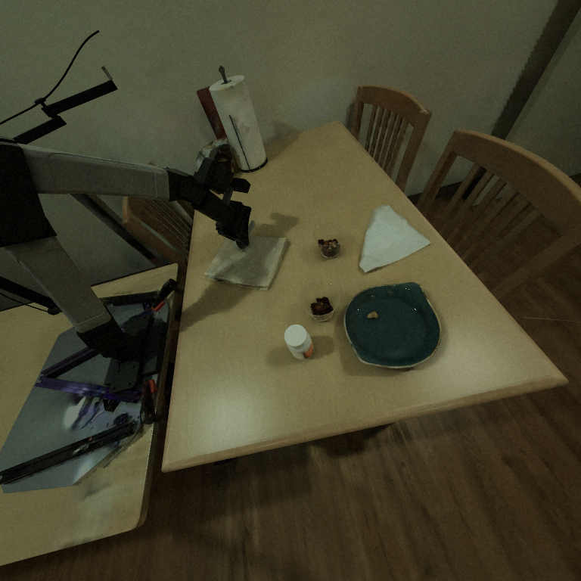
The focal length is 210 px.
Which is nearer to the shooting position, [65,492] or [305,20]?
[65,492]

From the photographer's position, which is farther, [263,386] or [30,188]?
[263,386]

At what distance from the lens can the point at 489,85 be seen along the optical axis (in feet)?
3.709

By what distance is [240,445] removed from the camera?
1.317ft

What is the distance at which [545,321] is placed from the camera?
1079 mm

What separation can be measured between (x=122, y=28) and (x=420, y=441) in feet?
6.749

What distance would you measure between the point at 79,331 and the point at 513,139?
2.085m

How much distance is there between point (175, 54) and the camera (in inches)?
34.11

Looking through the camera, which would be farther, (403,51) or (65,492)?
(403,51)

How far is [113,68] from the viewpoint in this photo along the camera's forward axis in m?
0.868

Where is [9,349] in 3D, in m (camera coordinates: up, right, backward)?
(-0.200, -0.959, -0.717)

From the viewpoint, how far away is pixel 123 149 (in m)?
1.093

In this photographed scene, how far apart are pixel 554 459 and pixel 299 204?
1.397 meters

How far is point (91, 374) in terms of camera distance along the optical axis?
1.907 ft

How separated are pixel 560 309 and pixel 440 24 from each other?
1479mm

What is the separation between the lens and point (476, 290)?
46.9 cm

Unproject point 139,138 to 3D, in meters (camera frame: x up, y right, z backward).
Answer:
(0.773, -0.766, -1.066)
